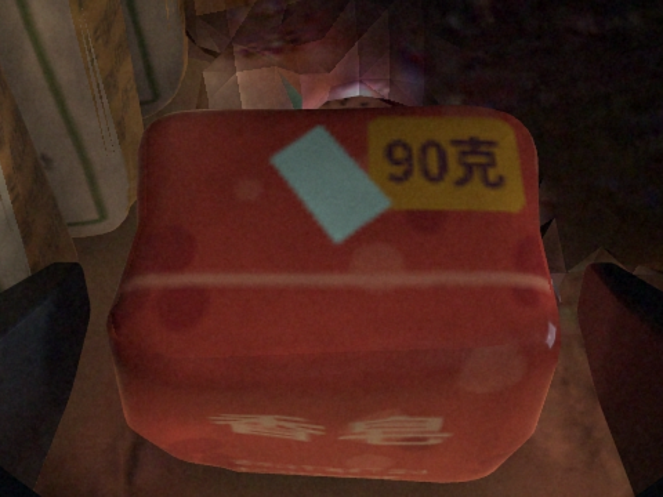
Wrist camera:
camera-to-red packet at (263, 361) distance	10.3 centimetres
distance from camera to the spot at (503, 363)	10.4 centimetres
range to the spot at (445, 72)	17.4 centimetres
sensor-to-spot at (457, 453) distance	12.9 centimetres
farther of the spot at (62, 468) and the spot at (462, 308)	the spot at (62, 468)
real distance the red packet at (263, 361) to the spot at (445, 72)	9.7 centimetres
